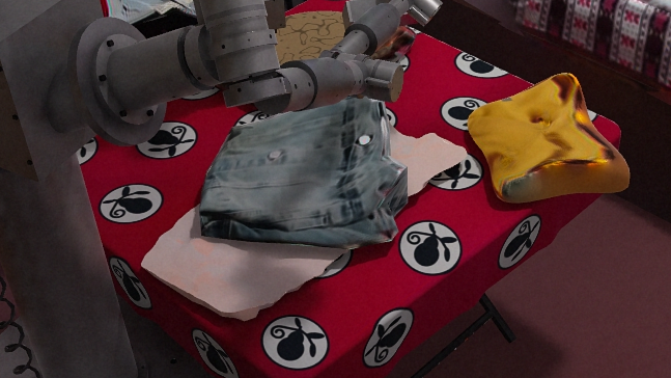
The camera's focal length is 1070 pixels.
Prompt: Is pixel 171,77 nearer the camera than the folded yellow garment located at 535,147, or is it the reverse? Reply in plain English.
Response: That's pixel 171,77.

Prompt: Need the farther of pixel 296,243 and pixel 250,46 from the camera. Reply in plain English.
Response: Pixel 296,243 is more distant.

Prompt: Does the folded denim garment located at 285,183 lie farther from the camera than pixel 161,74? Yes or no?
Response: yes

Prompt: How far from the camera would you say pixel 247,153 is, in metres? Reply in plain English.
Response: 1.88 metres or so.

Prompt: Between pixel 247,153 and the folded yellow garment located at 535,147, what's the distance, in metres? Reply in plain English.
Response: Roughly 0.51 metres in a straight line.

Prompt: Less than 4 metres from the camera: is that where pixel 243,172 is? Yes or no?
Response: yes

